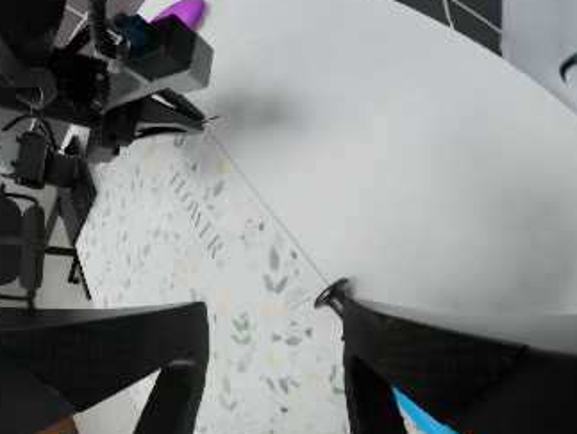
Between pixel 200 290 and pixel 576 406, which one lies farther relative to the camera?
pixel 200 290

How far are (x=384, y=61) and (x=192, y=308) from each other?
0.885 feet

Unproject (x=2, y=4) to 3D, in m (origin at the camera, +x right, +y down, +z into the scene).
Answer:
(-0.147, -0.106, 0.100)

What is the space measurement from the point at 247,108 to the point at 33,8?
9.48 inches

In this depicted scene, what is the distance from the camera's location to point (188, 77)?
182 millimetres

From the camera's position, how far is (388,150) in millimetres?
252

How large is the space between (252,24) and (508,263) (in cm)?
36.4

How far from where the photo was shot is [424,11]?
252 mm

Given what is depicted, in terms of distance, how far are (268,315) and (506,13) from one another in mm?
304

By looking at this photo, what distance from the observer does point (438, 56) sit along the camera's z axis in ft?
0.769

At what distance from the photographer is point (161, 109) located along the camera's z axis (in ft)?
0.800

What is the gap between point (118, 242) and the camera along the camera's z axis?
44.1 centimetres

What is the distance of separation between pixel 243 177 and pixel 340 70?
13.9 centimetres

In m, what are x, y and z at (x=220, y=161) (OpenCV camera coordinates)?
(-0.072, -0.059, 0.346)

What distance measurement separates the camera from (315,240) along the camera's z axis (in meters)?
0.277

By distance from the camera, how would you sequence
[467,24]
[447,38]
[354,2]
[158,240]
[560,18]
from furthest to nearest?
[158,240]
[354,2]
[447,38]
[467,24]
[560,18]

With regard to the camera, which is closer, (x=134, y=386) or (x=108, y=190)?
(x=134, y=386)

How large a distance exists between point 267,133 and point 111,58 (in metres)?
0.178

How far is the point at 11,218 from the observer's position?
1298 millimetres

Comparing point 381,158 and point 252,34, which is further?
point 252,34

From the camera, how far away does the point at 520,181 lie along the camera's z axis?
19.5cm

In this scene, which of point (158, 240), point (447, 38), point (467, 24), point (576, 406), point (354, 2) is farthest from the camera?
point (158, 240)

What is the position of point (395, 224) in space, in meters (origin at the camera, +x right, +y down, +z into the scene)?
(0.081, 0.006, 0.243)
